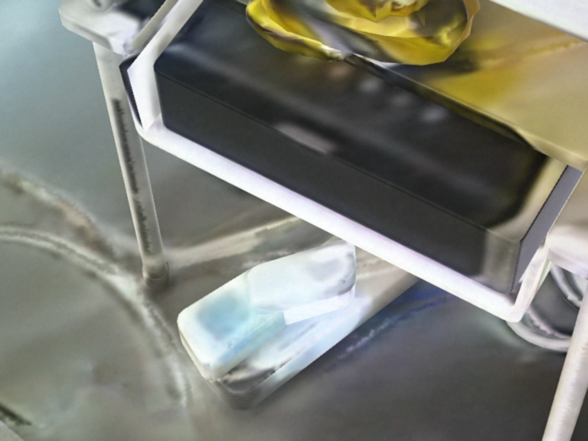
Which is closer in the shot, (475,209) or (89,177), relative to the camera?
(475,209)

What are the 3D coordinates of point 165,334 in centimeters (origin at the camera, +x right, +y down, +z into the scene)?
(-8.4, 7.5, 99.8)

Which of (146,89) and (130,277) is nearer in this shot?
(146,89)

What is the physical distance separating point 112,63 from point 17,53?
13.34 inches

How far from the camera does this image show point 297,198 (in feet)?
2.570

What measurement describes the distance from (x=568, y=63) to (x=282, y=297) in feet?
0.870

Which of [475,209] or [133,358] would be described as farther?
[133,358]

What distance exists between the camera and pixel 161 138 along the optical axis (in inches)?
31.69

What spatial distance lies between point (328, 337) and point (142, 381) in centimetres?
12.4

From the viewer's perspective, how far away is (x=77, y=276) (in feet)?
3.352

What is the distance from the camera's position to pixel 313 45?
0.734m

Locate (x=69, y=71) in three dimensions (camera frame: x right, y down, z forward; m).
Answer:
(-0.164, -0.109, 1.111)

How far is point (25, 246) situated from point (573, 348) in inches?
16.59

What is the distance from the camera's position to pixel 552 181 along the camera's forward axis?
723 millimetres

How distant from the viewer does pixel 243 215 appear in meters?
1.043

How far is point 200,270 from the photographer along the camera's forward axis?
3.352ft

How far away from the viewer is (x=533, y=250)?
750 millimetres

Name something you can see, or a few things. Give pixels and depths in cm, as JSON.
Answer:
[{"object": "pale rectangular block", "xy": [308, 312], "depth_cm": 95.5}]
